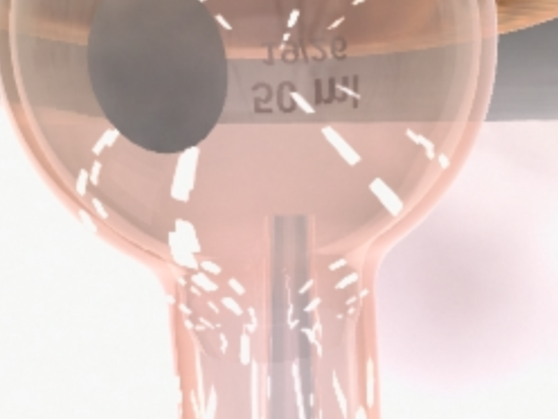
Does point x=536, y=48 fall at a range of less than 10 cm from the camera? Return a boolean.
False
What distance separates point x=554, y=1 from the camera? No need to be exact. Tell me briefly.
The depth at point x=554, y=1 is 6 cm.
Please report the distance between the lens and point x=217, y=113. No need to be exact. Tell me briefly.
Judging by eye, point x=217, y=113 is 4 cm from the camera.
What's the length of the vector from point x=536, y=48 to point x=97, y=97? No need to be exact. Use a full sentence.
Measured in 3D, the distance from point x=536, y=48 to point x=97, y=97 is 25 cm.
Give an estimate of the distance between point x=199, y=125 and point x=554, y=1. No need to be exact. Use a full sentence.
The actual distance between point x=199, y=125 and point x=554, y=1 is close to 5 cm.
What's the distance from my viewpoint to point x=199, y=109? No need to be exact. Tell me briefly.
The depth of point x=199, y=109 is 4 cm.
